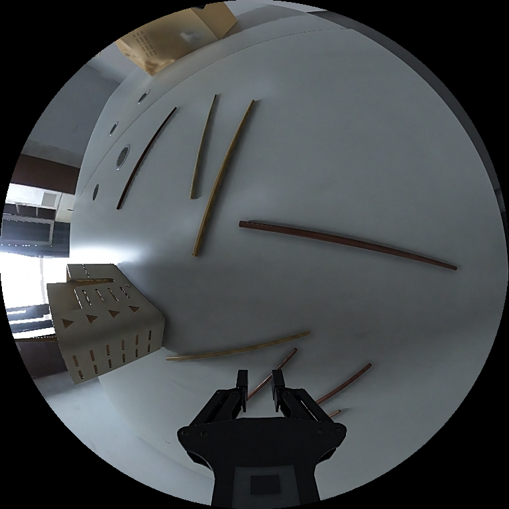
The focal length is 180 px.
Prompt: What is the forward (approach-axis) distance from the jaw tips to the cream utensil holder at [99, 323]? I need it in centimetres. Roughly is fine. Reply in plain English.
Response: The cream utensil holder at [99, 323]: 2 cm.

Prompt: Estimate the distance between the fingertips and the pale chopstick at [192, 185]. I need it in centimetres. Roughly is fine. Reply in plain English.
Response: Distance is 23 cm.

Prompt: Project the fingertip-to-yellowish brown chopstick at [235, 350] vector onto the approach axis: how long is it? I need it in centimetres. Roughly is fine. Reply in plain English.
Response: Around 6 cm to go.

